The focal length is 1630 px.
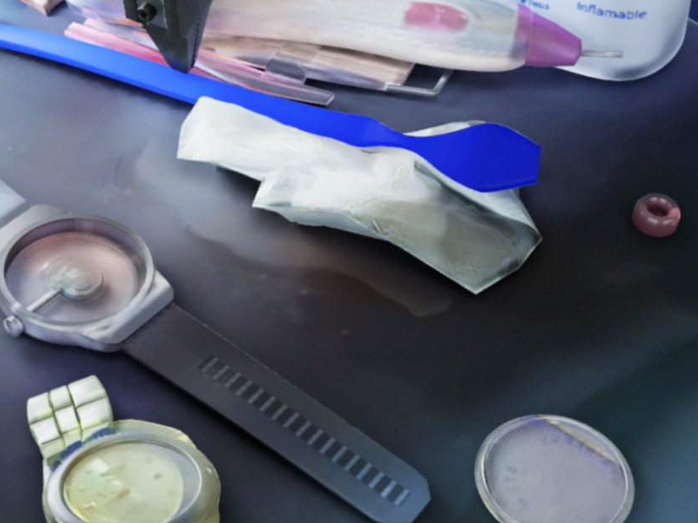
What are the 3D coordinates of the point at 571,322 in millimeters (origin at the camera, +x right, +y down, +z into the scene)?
(68, 19, 497)

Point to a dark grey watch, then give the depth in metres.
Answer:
(40, 249), 0.493 metres

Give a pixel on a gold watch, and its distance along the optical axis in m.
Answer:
(90, 502), 0.419 m

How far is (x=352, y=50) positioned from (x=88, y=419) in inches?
7.31

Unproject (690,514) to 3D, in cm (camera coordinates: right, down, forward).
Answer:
(9.5, 7.0, 45.2)

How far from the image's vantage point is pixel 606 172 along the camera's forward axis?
0.55 m

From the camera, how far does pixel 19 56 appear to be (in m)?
0.56

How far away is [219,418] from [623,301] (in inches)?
5.26

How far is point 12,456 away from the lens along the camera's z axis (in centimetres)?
44.5

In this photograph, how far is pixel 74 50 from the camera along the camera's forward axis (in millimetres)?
551

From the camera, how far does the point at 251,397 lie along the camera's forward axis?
457 mm

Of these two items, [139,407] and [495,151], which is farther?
[495,151]

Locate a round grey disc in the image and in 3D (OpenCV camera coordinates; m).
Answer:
[567, 461], at (0.061, 0.056, 0.459)

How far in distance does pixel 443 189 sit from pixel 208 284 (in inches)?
3.19

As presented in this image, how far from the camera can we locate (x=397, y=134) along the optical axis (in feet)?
1.74

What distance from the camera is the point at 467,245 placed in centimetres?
49.5

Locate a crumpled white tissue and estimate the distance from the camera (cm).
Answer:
(393,194), 50.4 cm

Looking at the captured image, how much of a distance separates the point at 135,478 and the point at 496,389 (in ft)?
0.37

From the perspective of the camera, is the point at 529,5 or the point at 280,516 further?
the point at 529,5

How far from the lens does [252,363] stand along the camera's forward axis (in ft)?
1.53

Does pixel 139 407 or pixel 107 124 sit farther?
pixel 107 124
